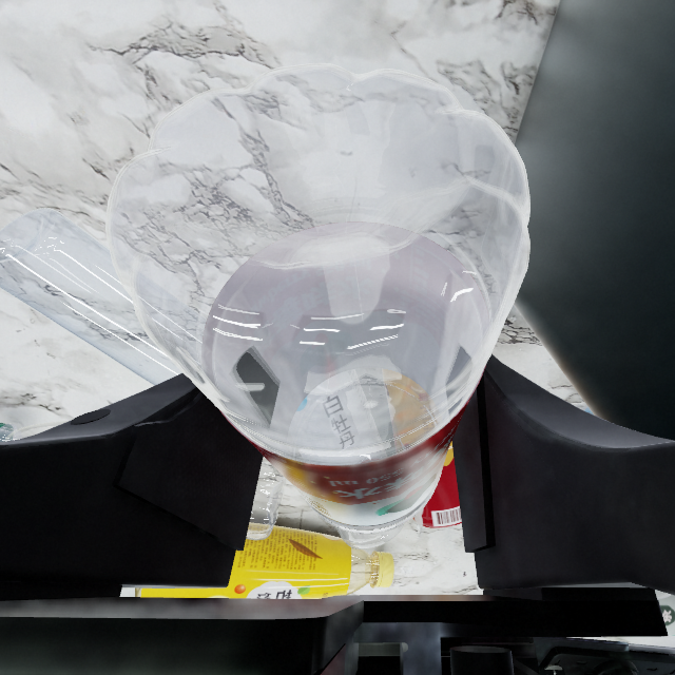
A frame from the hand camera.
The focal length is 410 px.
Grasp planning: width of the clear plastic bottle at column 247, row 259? ~5.6 cm.
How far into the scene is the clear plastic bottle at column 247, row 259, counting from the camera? ~4.7 cm.
